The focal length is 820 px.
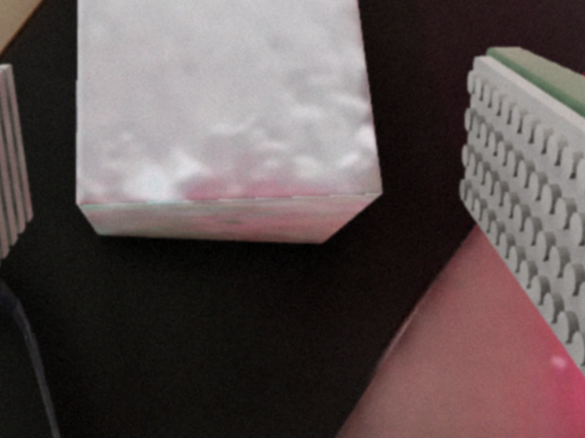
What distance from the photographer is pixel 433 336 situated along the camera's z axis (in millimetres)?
185

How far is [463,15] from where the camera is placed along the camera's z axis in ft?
0.63

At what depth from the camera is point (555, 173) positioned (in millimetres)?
84

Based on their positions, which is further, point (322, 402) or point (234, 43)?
point (322, 402)

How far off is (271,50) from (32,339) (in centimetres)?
7.7

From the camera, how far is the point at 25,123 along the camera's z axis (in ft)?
0.61

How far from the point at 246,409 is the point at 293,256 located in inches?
1.38

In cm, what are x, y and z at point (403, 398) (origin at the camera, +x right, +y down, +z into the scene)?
(2.5, 4.0, 18.3)

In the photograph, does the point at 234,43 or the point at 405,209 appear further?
the point at 405,209

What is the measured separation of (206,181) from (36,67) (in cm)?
7.5

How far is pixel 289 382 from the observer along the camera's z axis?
0.18 meters

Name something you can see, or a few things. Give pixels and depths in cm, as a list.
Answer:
- white block (268,43): 14.0 cm

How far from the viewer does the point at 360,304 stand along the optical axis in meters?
0.18

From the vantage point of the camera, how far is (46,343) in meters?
0.18

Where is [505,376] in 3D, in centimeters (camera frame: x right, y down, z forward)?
(4.8, 3.6, 18.5)

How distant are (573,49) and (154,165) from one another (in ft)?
0.36

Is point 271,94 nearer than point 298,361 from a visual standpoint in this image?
Yes

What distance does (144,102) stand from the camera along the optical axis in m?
0.14
